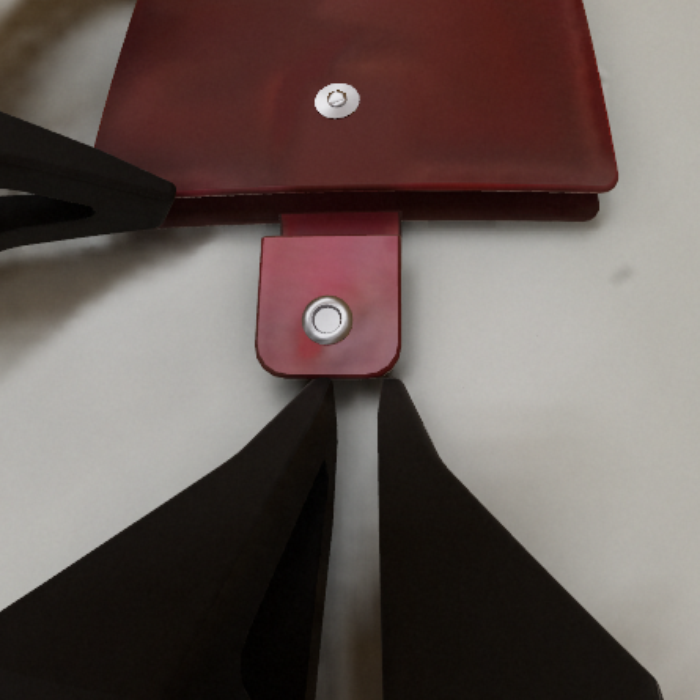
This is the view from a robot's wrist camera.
How far away from the viewer does the red card holder located at (x=493, y=35) sit?
Answer: 12.0 cm.
I'm wondering how far the spot at pixel (x=131, y=255) is from the red card holder located at (x=493, y=35).
Answer: 9.2 cm.
From the camera, how far is the spot at pixel (x=617, y=534)?
Answer: 10.8 cm.
How far would I have to move to get from the spot at pixel (x=378, y=254) to the spot at pixel (x=285, y=269) in a straight line?
Answer: 1.7 cm.
The spot at pixel (x=194, y=3) is how far from the camera?
Answer: 13.0 cm.
Which object, the spot at pixel (x=244, y=460) or the spot at pixel (x=285, y=269), has more distance to the camera?
Answer: The spot at pixel (x=285, y=269).
What's the z-distance of the spot at pixel (x=131, y=255) from the camera?
Answer: 13.3 cm.
Distance, the spot at pixel (x=244, y=460) to the spot at pixel (x=637, y=364)?
Answer: 8.2 cm.
